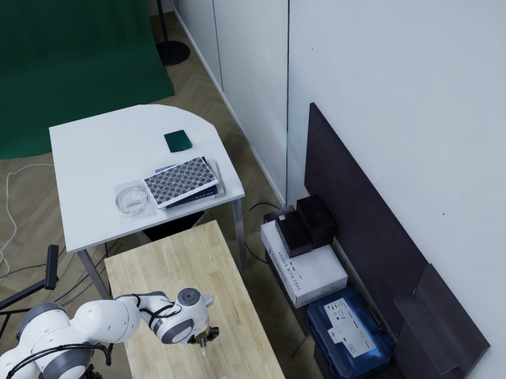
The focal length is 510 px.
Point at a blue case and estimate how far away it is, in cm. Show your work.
Position in the image: (338, 328)
Edges: (329, 294), (369, 375)
Size in pixels = √((369 − 329)² + (375 − 294)²) = 90 px
Real size ≈ 38.4 cm
Distance = focal length × real size / size in pixels = 510 × 38.4 / 90 = 217.6 cm
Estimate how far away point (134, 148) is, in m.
2.623
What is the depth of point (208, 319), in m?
1.693
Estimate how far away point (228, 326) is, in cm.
202.0
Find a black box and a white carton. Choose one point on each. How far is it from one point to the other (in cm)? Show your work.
Black box: pixel (296, 238), depth ≈ 237.5 cm
White carton: pixel (313, 269), depth ≈ 235.1 cm
Gap in the image plane ≈ 15.7 cm
Depth gap = 237.5 − 235.1 = 2.4 cm
Distance = √(gap in the image plane² + depth gap²) = √(15.7² + 2.4²) = 15.9 cm
